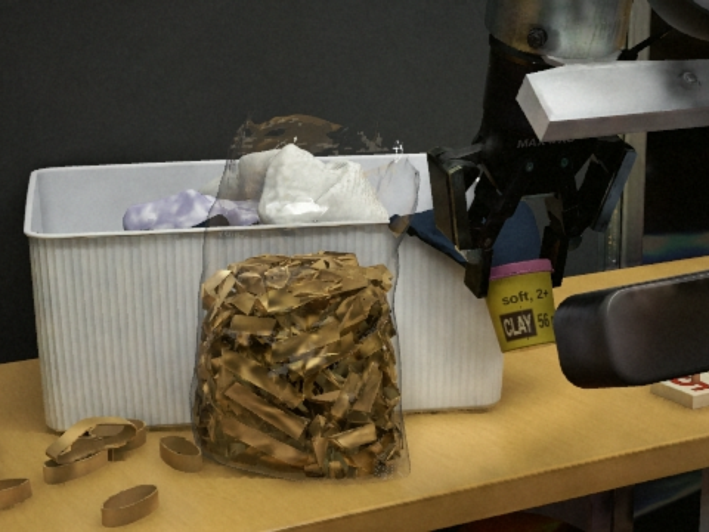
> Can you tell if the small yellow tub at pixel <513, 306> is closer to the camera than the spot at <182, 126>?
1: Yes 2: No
1
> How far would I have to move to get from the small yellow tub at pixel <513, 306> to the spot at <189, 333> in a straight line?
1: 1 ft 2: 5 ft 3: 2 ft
1
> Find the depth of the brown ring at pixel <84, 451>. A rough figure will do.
4 ft
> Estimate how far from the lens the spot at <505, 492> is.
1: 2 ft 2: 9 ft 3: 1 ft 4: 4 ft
4
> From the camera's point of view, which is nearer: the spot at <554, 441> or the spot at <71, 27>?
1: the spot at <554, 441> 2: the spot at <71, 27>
1
